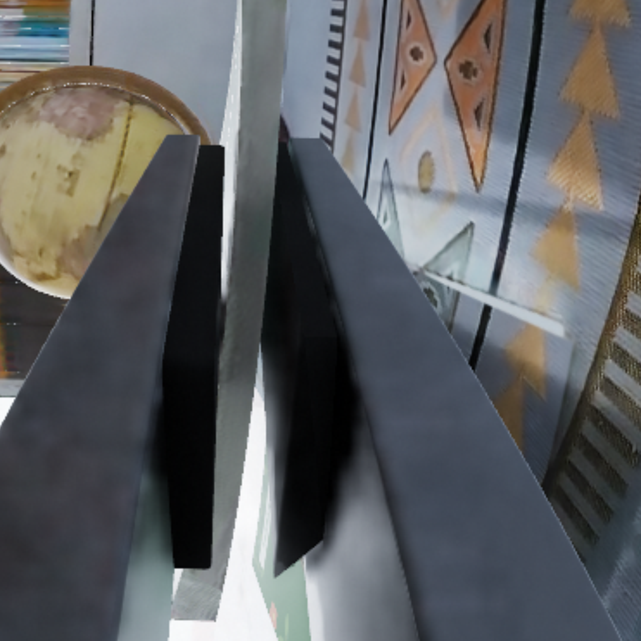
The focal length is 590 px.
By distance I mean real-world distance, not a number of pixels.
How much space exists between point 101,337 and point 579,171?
0.17 m

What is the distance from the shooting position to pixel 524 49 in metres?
0.18

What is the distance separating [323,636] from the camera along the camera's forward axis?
3.7 cm

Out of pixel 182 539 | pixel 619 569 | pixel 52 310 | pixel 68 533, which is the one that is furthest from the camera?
pixel 52 310

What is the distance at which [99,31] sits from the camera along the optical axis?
0.49m

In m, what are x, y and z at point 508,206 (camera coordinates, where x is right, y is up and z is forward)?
(0.069, 0.039, 0.206)

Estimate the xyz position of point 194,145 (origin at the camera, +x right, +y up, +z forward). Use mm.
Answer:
(-14, 19, 62)

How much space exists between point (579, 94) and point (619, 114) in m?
0.02

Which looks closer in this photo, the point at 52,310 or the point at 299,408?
the point at 299,408

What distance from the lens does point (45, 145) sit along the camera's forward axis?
0.37m

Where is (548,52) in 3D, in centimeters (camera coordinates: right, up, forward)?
(7.9, 8.4, 17.2)

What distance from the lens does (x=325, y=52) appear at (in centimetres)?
37.5

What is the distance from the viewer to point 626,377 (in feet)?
0.51

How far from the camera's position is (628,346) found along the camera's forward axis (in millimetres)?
155

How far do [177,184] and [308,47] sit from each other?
405 mm

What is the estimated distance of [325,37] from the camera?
0.37m

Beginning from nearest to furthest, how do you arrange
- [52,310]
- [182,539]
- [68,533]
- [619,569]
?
[68,533]
[182,539]
[619,569]
[52,310]

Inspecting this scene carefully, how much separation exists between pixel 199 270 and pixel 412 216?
0.25 metres

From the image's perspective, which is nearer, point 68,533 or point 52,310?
point 68,533

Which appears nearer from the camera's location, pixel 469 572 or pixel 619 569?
pixel 469 572

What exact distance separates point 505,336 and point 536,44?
104 millimetres

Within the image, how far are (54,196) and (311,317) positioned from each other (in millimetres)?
393

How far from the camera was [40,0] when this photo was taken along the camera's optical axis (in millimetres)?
471
